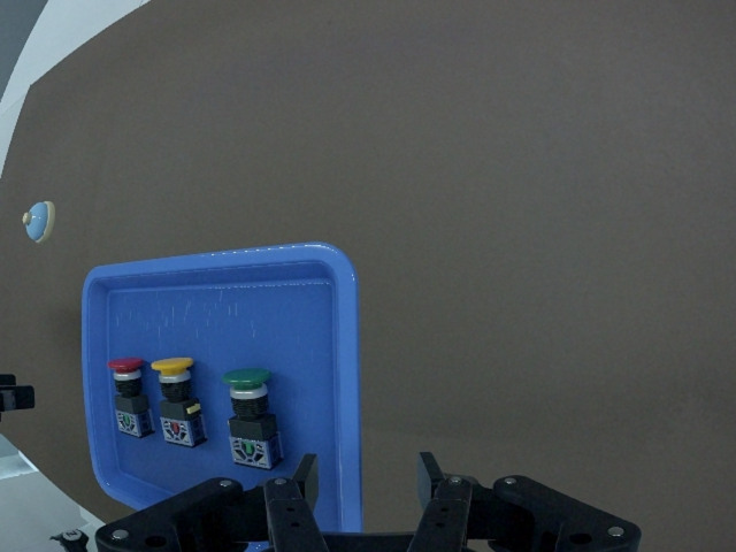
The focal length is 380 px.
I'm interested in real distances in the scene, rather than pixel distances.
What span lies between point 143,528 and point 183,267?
0.860 feet

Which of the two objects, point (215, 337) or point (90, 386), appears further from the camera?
point (90, 386)

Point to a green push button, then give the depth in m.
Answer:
(252, 426), 0.262 m

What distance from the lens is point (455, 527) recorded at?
7.9 centimetres

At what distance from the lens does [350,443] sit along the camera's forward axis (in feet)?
0.797

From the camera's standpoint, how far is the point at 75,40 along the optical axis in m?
0.535

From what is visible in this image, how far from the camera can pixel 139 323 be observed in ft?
1.130

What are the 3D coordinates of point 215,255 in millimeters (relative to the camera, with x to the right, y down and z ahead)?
(-123, -16, 292)

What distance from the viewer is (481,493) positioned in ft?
0.372

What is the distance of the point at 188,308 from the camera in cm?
32.5

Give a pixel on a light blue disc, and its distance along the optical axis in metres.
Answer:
(43, 225), 0.418 metres

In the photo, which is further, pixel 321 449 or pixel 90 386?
pixel 90 386

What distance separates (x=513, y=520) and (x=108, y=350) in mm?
427

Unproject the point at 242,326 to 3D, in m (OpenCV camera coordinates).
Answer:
(-0.105, 0.042, 0.305)

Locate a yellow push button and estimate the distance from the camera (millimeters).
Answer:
(179,429), 289 millimeters

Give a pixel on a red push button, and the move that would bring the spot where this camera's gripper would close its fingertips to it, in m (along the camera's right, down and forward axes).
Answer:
(132, 404), offset (-0.226, 0.032, 0.144)

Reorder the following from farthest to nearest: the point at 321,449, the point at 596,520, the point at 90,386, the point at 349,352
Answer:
1. the point at 90,386
2. the point at 321,449
3. the point at 349,352
4. the point at 596,520

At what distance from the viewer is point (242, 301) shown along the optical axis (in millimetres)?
307

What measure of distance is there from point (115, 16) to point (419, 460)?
2.691 feet

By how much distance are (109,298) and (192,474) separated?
0.705 ft

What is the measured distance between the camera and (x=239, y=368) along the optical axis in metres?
0.302
